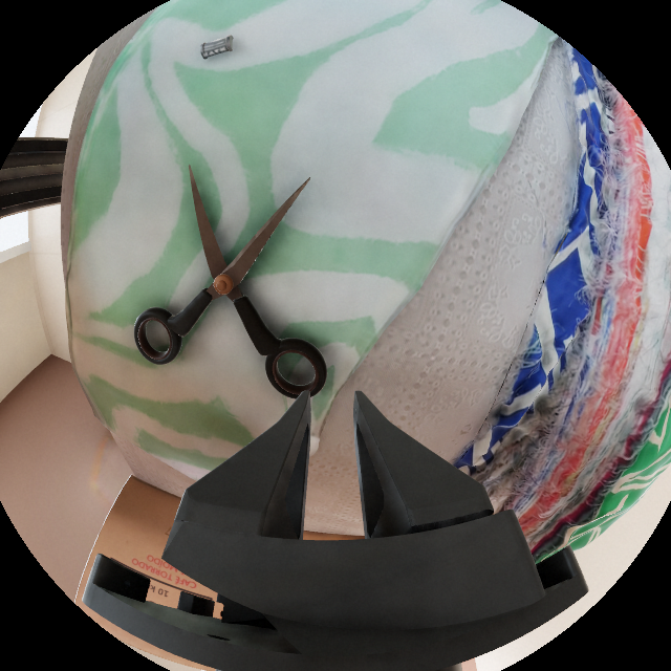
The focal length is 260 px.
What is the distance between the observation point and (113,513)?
0.167 meters

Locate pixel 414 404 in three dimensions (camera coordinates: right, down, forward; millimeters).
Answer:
(53, 46, 162)

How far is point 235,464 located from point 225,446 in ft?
0.497

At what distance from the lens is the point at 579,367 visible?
125 mm

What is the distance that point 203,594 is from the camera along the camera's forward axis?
14.5cm

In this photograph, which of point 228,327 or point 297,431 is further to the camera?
point 228,327

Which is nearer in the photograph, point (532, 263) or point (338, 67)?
point (338, 67)

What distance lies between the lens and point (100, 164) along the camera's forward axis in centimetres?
7.6

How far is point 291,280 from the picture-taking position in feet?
0.394

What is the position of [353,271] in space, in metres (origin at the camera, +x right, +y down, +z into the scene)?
(0.009, -0.030, 0.119)

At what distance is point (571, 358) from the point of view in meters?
0.134

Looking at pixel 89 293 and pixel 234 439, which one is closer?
pixel 89 293

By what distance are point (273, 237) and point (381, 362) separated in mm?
88

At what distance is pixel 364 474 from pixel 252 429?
0.106m

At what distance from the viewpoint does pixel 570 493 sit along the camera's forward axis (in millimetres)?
103

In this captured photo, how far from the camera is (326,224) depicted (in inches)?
4.25

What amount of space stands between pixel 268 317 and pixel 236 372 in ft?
0.142
